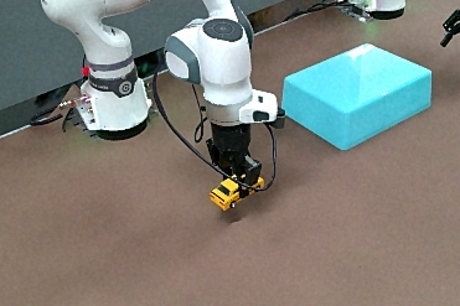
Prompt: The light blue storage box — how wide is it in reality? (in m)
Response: 0.35 m

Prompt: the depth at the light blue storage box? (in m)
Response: 1.36 m

